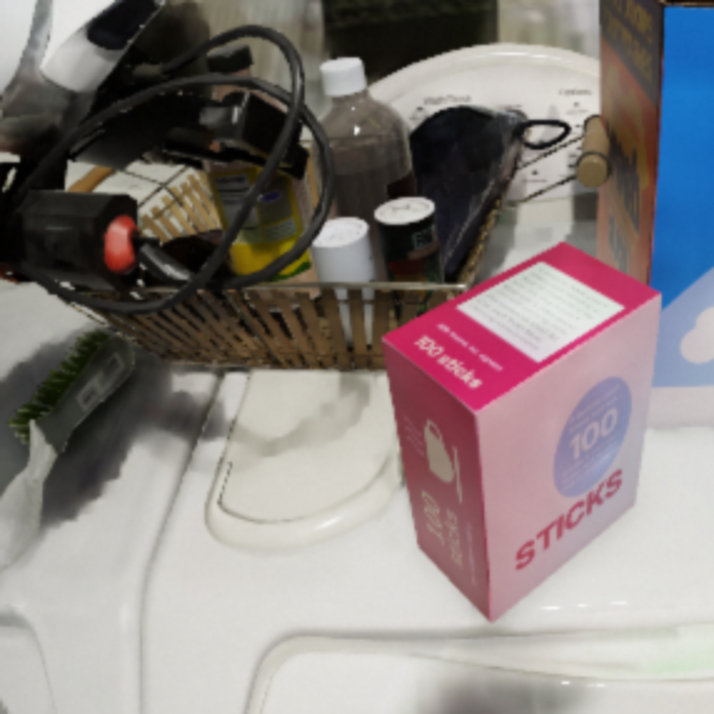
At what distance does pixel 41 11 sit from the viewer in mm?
275

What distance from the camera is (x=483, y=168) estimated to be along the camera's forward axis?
22.31 inches

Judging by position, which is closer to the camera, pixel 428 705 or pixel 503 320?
pixel 503 320

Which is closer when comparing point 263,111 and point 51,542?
point 263,111

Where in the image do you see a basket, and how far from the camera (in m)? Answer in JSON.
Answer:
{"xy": [278, 330], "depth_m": 0.500}

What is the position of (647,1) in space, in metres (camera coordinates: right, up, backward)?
(0.133, 0.178, -0.303)

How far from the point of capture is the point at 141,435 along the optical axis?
538 millimetres

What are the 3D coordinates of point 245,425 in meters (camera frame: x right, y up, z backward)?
(-0.078, -0.047, -0.501)

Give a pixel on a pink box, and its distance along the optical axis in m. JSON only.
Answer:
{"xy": [480, 400], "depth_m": 0.268}

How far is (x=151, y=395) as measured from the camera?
57.6 cm

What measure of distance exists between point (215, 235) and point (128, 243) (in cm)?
24.9

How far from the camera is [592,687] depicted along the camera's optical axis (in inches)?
12.99

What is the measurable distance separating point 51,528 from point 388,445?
9.91 inches

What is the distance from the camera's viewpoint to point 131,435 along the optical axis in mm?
541

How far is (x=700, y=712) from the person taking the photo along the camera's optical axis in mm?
310

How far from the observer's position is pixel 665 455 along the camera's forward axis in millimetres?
413

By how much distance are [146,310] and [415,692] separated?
236 millimetres

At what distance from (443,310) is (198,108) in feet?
0.585

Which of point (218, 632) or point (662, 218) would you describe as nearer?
point (662, 218)
